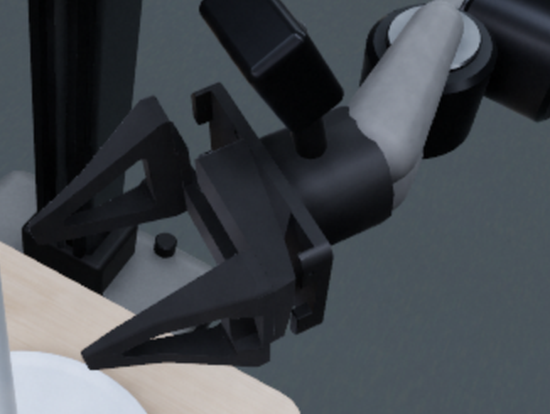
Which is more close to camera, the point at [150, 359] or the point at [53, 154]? The point at [150, 359].
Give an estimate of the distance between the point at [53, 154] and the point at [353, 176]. 79.5 cm.
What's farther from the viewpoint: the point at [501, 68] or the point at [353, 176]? The point at [501, 68].
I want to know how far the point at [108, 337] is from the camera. 27.0 cm.
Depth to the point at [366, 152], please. 30.7 cm.
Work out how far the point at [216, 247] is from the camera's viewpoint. 32.8 cm.
